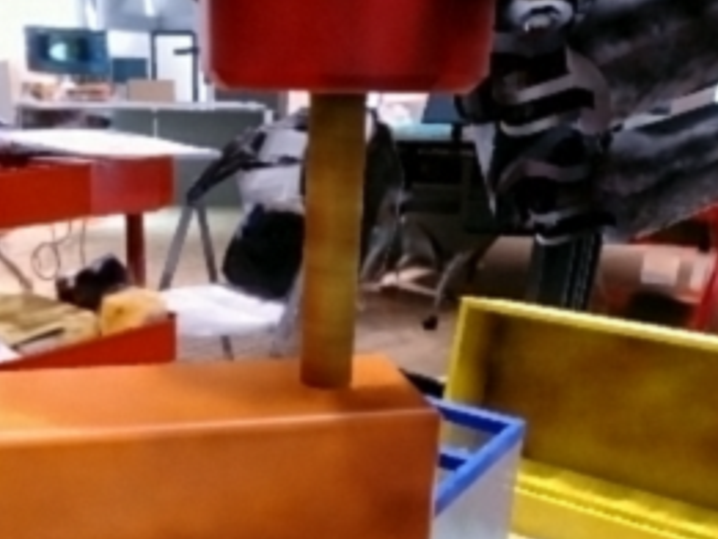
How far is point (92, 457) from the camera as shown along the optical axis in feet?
0.147

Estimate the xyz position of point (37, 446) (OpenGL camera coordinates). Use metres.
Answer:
(-0.019, -0.010, -0.044)

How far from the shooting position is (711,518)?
31.9 cm

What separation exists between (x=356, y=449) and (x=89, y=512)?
0.056ft

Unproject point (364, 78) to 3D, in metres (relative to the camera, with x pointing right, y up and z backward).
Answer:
(0.000, 0.009, -0.043)

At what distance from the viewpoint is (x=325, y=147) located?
5.0 centimetres

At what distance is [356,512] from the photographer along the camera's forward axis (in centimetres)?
5.1

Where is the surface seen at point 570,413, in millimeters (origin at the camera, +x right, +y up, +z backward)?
(93, -66, -362)

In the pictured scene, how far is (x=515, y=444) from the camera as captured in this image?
0.723 feet

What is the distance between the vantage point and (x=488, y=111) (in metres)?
0.106

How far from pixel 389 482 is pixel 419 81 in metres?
0.024

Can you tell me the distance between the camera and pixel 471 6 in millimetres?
46

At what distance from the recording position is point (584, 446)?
35.8 centimetres

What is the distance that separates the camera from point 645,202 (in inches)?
4.10
